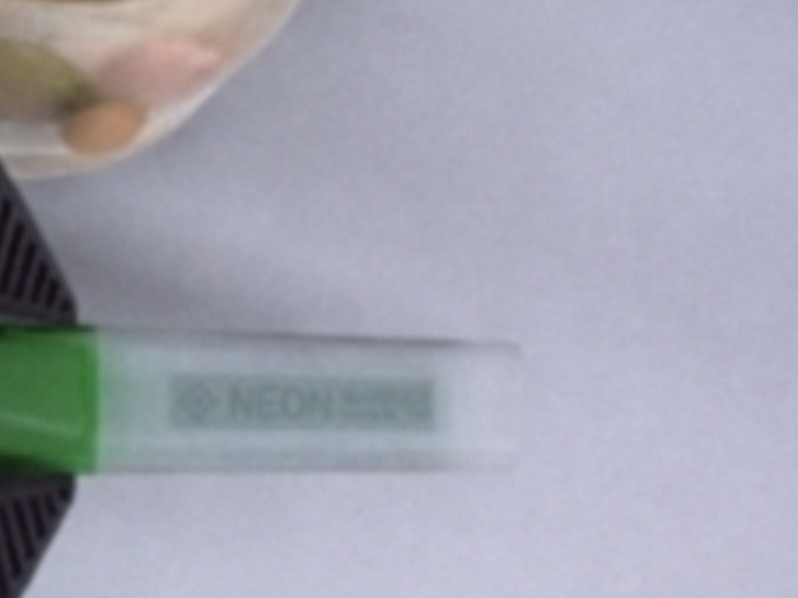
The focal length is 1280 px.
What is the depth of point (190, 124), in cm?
30.0
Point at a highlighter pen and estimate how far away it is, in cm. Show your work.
Location: (271, 389)
Edges: (98, 400), (524, 400)
Size in pixels = 524 − 98 = 426 px
True size ≈ 7.3 cm
Depth = focal length × true size / size in pixels = 1280 × 7.3 / 426 = 21.9 cm
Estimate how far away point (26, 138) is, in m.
0.230
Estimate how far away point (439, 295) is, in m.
0.327
